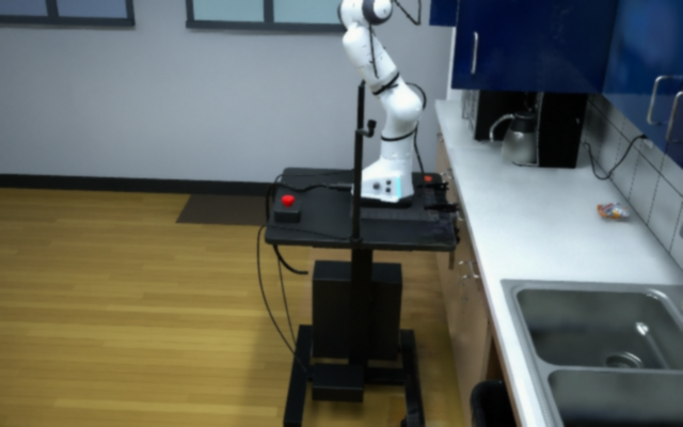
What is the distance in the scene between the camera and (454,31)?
371.2 centimetres

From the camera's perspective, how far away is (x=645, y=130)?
62.94 inches

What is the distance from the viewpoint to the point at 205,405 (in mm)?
2815

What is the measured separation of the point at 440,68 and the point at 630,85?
2.602m

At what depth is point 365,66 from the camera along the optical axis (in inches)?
87.73

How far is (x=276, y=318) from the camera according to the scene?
3.372 metres

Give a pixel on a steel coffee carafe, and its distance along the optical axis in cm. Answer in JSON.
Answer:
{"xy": [517, 143], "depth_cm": 291.8}

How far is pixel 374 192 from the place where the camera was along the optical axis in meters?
2.447

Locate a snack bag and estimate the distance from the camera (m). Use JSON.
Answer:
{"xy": [615, 209], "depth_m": 2.479}

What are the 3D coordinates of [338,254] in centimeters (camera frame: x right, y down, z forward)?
(-1.5, 23.4, 395.3)

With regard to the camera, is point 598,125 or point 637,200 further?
point 598,125

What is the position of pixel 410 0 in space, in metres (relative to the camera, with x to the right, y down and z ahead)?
(0.403, -1.246, 4.065)

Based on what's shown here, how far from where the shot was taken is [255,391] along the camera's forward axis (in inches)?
114.03

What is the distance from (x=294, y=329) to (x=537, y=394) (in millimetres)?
1796

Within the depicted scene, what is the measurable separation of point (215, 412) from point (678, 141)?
2.040 metres

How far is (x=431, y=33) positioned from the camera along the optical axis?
414.3 centimetres

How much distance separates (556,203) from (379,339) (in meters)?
0.898

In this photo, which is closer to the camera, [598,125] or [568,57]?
[568,57]

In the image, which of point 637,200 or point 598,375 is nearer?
point 598,375
